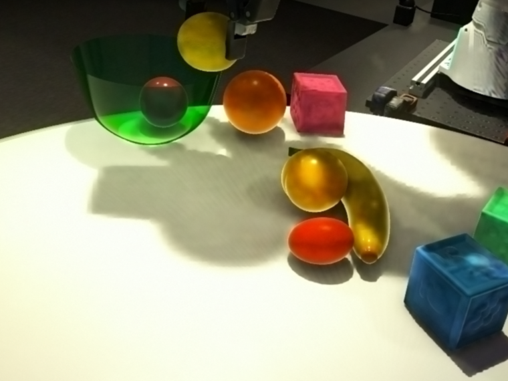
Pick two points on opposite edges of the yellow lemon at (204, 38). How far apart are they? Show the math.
Actual size ≈ 5.3 cm
Edge pixels: (200, 13), (210, 71)
Apparent size = √((210 − 200)² + (71 − 13)²) = 59 px
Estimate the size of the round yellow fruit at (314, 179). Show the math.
Actual size ≈ 5.9 cm
Edge pixels: (291, 156), (337, 202)
Apparent size = √((337 − 291)² + (202 − 156)²) = 65 px
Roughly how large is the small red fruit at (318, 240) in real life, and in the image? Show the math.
Actual size ≈ 5.4 cm
Edge pixels: (287, 240), (354, 240)
Apparent size = 354 − 287 = 67 px
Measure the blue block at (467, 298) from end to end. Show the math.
Actual size ≈ 8.7 cm
Edge pixels: (413, 256), (503, 327)
Apparent size = √((503 − 413)² + (327 − 256)²) = 115 px
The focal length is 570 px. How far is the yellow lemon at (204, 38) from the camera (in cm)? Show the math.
Distance = focal length × actual size / apparent size = 570 × 5.3 / 59 = 51.2 cm
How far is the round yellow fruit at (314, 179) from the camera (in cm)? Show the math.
Distance = focal length × actual size / apparent size = 570 × 5.9 / 65 = 51.7 cm
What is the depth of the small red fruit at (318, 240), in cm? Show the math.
Distance = focal length × actual size / apparent size = 570 × 5.4 / 67 = 45.9 cm
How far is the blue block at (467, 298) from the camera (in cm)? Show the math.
Distance = focal length × actual size / apparent size = 570 × 8.7 / 115 = 43.1 cm
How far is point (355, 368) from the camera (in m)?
0.381
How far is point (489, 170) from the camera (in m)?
0.663
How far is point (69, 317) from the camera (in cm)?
38.3
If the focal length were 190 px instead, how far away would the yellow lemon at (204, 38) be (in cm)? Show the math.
Distance = focal length × actual size / apparent size = 190 × 5.3 / 59 = 17.1 cm
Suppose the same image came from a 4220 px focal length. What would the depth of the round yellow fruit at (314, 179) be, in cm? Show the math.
Distance = focal length × actual size / apparent size = 4220 × 5.9 / 65 = 383.0 cm
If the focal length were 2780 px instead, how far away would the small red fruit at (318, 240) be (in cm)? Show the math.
Distance = focal length × actual size / apparent size = 2780 × 5.4 / 67 = 224.1 cm
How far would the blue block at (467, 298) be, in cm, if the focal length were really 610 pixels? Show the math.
Distance = focal length × actual size / apparent size = 610 × 8.7 / 115 = 46.1 cm
